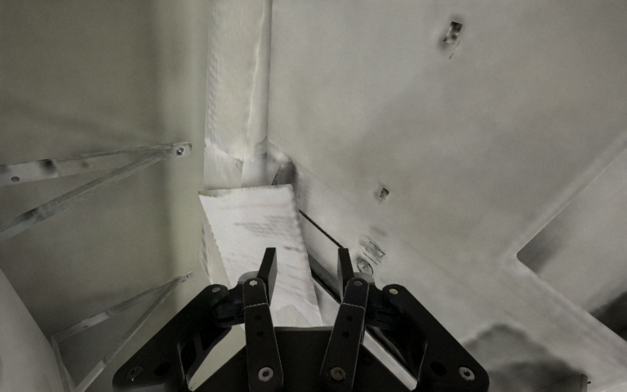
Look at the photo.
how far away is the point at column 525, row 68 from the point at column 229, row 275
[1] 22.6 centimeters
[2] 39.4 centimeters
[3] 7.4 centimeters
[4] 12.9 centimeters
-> 2
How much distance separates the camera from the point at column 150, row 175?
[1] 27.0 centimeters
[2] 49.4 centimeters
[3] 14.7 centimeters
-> 2
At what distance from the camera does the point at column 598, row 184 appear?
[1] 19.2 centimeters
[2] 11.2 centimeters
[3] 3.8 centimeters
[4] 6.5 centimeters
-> 1
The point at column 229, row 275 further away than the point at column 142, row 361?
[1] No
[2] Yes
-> 2
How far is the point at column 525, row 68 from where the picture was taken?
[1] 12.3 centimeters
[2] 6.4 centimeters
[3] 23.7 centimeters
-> 1
